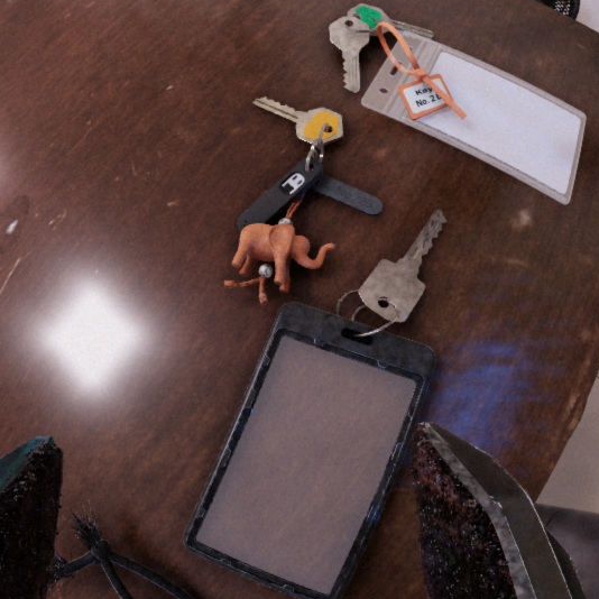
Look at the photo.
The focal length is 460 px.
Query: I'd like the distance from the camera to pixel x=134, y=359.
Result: Roughly 187 mm
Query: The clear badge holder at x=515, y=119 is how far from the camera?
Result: Roughly 207 mm
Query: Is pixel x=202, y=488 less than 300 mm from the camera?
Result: Yes
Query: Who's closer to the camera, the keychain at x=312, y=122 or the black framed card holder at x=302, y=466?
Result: The black framed card holder
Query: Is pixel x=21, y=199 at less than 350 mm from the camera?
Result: Yes
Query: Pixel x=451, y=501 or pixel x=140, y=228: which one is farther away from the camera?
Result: Pixel x=140, y=228
